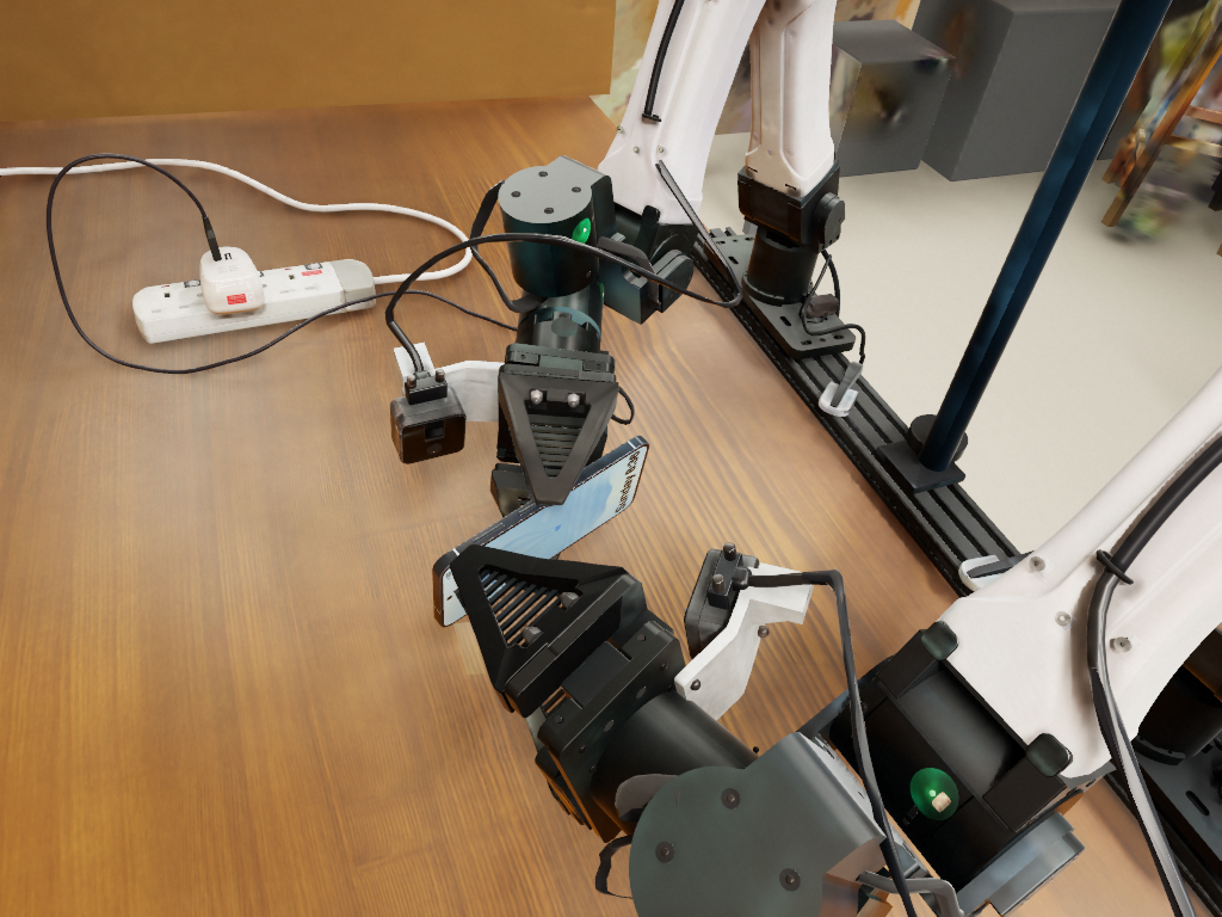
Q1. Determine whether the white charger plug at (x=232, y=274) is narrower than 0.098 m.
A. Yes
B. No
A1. A. Yes

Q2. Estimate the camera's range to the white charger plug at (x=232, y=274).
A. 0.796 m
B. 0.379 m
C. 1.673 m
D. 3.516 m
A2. A. 0.796 m

